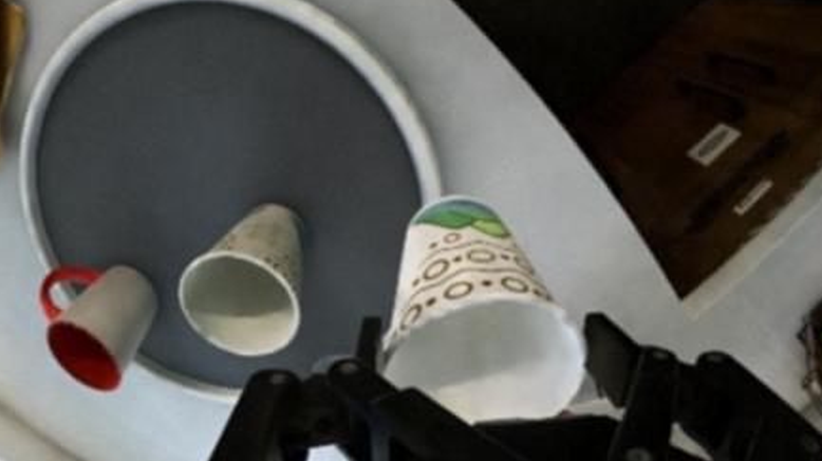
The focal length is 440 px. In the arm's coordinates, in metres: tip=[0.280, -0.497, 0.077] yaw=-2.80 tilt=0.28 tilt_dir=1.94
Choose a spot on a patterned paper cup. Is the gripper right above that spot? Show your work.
Patterned paper cup: pixel (213, 291)
Where the gripper would land: (455, 228)
Error right in the image ≈ -0.180 m
Error up in the image ≈ -0.078 m
Image right, in the arm's axes = (cos(yaw), sin(yaw)) = (cos(-2.80), sin(-2.80)) = (-0.942, -0.335)
Image up, in the arm's axes = (-sin(yaw), cos(yaw)) = (0.335, -0.942)
Move = error right × image right + error up × image up = -0.180 × (-0.942, -0.335) + (-0.078) × (0.335, -0.942) = (0.143, 0.134) m
Target = tip + move = (0.280, -0.497) + (0.143, 0.134) = (0.423, -0.363) m
Distance to move = √(0.143² + 0.134²) = 0.196 m
Lined up (within 0.02 m)? 0.196 ≥ 0.02, so no
